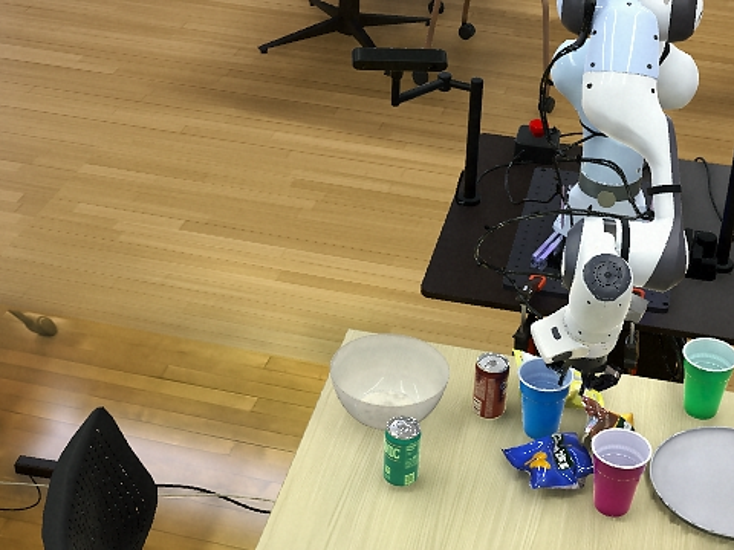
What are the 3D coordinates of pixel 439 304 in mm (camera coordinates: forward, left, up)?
(4008, -200, -82)

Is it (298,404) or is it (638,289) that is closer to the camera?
(638,289)

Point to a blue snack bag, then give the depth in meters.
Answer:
(546, 468), 2.282 meters

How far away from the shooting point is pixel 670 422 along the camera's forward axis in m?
2.464

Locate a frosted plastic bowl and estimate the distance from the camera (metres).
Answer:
(366, 379), 2.507 metres

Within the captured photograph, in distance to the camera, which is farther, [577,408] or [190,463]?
[190,463]

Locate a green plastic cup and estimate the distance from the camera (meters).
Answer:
[702, 376], 2.409 meters

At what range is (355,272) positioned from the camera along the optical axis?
13.560 ft

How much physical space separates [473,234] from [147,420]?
1.111 meters

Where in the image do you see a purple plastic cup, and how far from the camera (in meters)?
(623,456), 2.275 meters

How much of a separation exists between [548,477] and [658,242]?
41.8 centimetres

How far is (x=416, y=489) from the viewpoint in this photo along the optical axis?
230.3 centimetres

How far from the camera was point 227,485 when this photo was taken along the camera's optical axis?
335.7cm

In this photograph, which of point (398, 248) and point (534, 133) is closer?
point (534, 133)

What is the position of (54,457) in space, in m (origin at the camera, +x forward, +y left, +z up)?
(3.421, 0.735, -0.429)

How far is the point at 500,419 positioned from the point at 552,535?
0.928ft

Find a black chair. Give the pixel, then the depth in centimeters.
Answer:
(80,524), 208.8 centimeters

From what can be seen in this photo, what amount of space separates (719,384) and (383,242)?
1954mm

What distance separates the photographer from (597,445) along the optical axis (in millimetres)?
2253

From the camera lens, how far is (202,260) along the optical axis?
13.662 ft

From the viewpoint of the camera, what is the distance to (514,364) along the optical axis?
258.6 centimetres

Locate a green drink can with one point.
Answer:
[405, 434]

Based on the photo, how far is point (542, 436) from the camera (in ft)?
7.884
